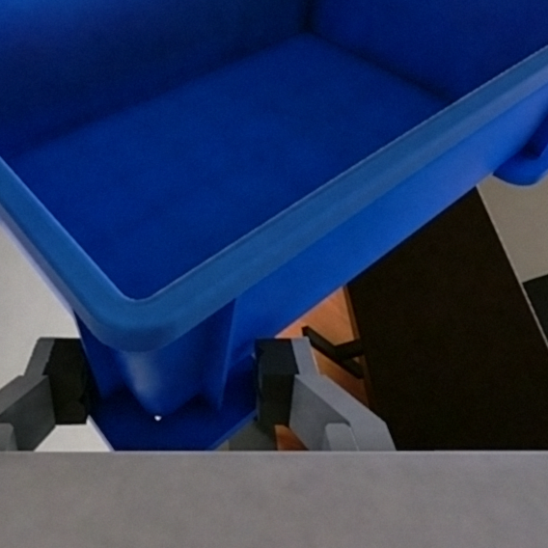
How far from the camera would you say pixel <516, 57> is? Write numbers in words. Two hundred forty-eight millimetres
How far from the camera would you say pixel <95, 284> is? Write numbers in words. Ninety-six millimetres
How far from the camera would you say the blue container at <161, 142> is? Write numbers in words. Two hundred thirty-four millimetres
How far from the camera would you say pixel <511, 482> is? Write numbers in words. One hundred fourteen millimetres
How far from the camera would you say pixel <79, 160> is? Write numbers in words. Two hundred twenty-one millimetres
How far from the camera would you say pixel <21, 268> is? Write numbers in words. Two hundred fifty-eight millimetres
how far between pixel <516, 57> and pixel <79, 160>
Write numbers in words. One hundred ninety-one millimetres
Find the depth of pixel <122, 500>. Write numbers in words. One hundred millimetres
